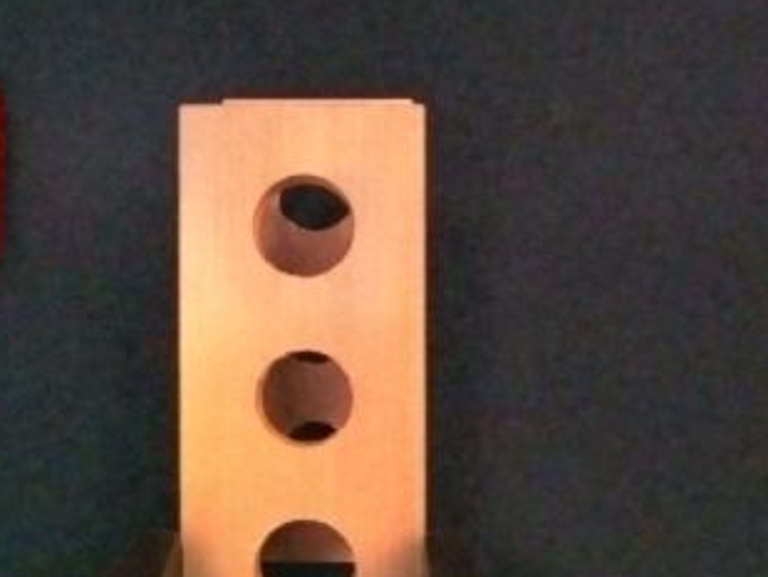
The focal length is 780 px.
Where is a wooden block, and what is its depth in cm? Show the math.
Pixel: (372, 167)
Endpoints: (180, 398), (426, 398)
Size in the image = 426 - 180 = 246 px
Actual size: about 2.9 cm
Distance = focal length * actual size / size in the image = 780 * 2.9 / 246 = 9.2 cm
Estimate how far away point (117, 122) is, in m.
0.125
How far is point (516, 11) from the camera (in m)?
0.127
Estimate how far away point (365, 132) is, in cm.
9.3
